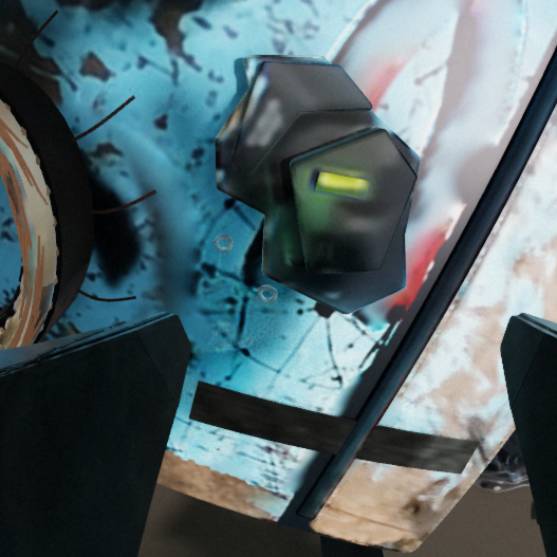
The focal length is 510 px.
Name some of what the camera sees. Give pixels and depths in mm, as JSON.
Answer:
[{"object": "black faceted block", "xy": [344, 235], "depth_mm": 145}, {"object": "dark grey flat strip", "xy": [278, 414], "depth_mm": 190}]

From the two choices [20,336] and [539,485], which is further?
[20,336]

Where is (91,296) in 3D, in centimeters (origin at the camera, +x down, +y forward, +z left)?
(0.8, 17.0, 6.6)

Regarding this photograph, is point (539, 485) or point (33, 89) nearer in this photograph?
point (539, 485)

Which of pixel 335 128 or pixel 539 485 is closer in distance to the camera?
pixel 539 485

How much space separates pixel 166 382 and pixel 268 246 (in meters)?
0.071

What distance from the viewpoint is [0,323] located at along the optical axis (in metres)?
0.148

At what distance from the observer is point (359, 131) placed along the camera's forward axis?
0.466ft

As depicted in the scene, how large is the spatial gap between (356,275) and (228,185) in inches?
1.92

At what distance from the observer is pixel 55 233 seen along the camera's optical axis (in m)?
0.137

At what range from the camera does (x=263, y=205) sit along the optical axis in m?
0.151

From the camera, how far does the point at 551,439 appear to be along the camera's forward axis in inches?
2.67

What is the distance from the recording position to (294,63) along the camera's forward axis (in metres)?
0.131

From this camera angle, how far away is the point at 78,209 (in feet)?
0.488

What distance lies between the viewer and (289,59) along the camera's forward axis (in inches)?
5.32

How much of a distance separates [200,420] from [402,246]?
0.337 ft

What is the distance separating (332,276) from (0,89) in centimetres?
11.6

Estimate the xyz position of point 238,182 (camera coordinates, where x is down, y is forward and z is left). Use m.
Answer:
(-0.028, 0.149, 0.012)
